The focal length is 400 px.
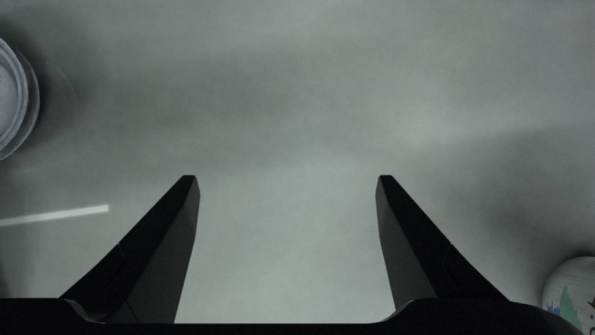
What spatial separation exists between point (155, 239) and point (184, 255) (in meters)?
0.020

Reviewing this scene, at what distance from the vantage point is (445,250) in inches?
3.99

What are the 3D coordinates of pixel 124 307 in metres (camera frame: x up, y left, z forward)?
(-0.031, 0.038, 0.089)

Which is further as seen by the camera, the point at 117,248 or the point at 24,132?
the point at 24,132

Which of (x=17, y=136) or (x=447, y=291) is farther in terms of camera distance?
(x=17, y=136)

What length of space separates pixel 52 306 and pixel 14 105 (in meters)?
0.296

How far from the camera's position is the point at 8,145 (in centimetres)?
25.7

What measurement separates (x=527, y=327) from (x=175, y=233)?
0.343 ft

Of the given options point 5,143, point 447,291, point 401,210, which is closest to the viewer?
point 447,291

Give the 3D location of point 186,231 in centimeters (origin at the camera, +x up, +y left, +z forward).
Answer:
(-2.0, 3.4, 12.3)

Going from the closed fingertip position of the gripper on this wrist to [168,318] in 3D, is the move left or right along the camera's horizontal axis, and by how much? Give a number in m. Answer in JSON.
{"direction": "left", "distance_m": 0.034}

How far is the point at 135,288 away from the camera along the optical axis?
9.3 centimetres

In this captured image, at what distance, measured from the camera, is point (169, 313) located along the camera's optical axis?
115mm

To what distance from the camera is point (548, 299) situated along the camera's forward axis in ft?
0.841

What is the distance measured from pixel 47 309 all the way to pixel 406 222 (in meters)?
0.099

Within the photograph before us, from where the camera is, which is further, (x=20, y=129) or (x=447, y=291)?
(x=20, y=129)

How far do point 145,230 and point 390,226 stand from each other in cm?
6.9

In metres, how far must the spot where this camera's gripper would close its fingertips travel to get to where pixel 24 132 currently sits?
0.213

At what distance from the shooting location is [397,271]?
116 mm

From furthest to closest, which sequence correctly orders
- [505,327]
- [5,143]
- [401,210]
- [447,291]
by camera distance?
[5,143]
[401,210]
[447,291]
[505,327]

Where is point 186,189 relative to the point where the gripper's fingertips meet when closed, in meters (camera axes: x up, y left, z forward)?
(-0.001, 0.031, -0.013)

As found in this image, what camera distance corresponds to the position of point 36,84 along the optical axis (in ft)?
0.838

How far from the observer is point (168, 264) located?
11.1 centimetres

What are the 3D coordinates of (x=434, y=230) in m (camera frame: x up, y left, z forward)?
(-0.017, -0.037, 0.108)

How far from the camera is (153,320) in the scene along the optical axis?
0.105m

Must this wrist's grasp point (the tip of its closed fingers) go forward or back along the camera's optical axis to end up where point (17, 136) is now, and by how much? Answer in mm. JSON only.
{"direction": "forward", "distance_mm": 121}
